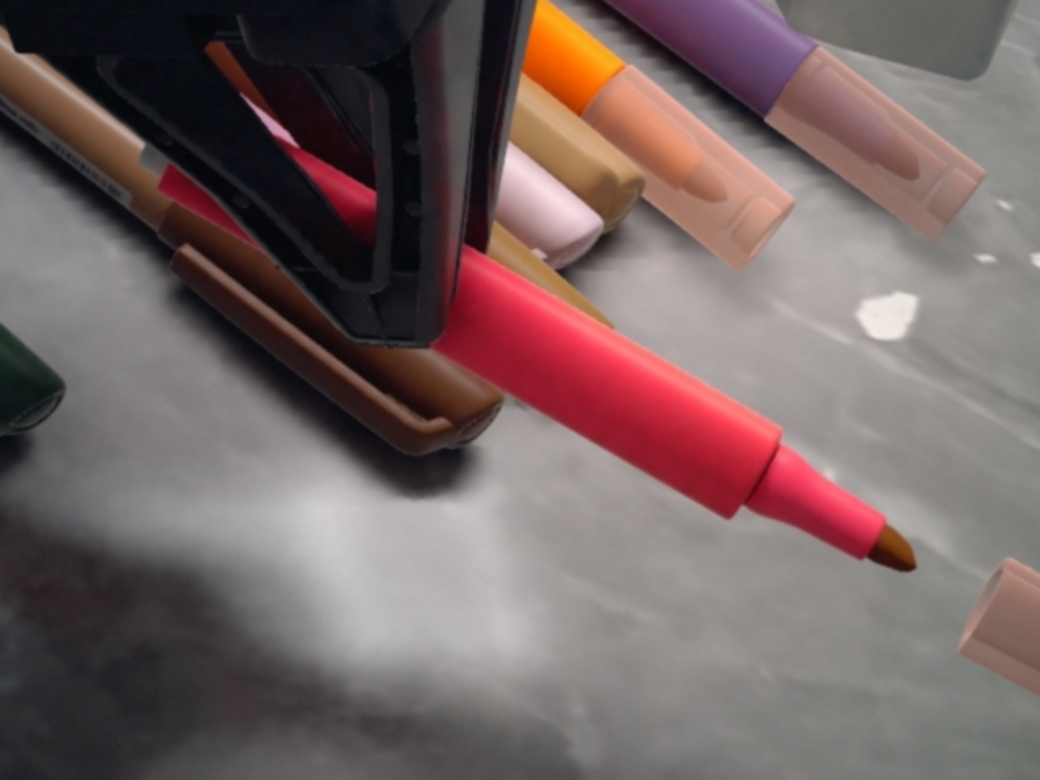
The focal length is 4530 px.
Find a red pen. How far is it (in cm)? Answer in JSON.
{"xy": [704, 445], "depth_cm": 63.6}
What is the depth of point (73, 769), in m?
0.633
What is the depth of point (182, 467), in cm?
67.1
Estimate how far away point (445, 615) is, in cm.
67.3
